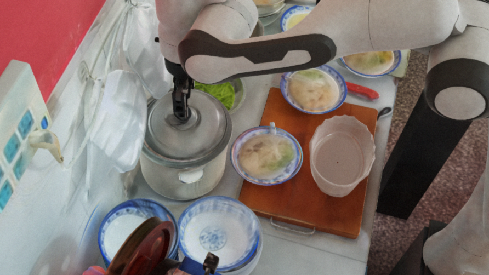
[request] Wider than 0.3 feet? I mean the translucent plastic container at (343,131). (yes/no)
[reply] Yes.
